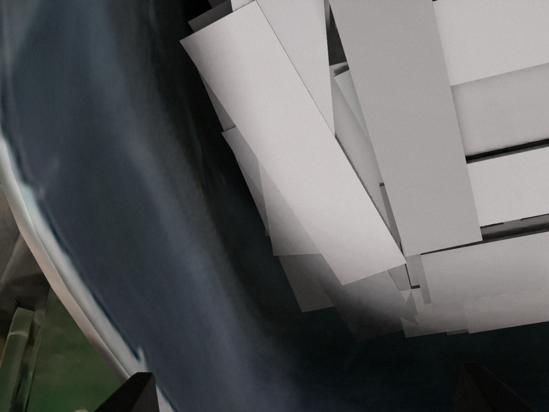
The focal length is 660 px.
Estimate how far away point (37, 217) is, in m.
0.137
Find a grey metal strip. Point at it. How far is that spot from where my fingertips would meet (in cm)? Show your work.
Where the fingertips would meet: pixel (304, 393), depth ~ 11.1 cm
Grey metal strip: pixel (414, 82), depth ~ 26.2 cm
Ahead = object depth - fingertip depth = 26.2 - 11.1 = 15.1 cm
Right of the fingertips ~ 5.0 cm
Down from the fingertips ~ -8.1 cm
Total distance = sqrt(ahead**2 + right**2 + down**2) = sqrt(15.1**2 + 5.0**2 + (-8.1)**2) = 17.8 cm
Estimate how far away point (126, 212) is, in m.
0.196
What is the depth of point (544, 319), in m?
0.351
